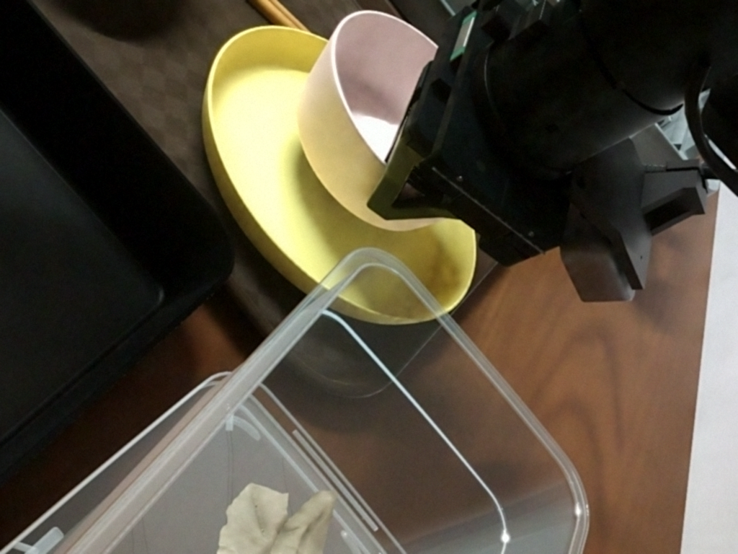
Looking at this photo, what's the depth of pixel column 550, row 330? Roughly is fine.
Pixel column 550, row 330 sits about 0.58 m away.

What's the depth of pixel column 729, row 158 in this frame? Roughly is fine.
I'd say 0.31 m.

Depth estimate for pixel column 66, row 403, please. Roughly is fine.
That's 0.29 m.

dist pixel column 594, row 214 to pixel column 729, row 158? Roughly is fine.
Around 0.06 m.

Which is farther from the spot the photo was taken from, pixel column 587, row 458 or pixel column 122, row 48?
I'd go with pixel column 587, row 458.

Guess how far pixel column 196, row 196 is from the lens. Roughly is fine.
It's about 0.35 m away.

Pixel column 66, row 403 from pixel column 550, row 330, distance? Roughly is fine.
I'd say 0.37 m.

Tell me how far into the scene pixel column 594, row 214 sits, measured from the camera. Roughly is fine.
Roughly 0.35 m.

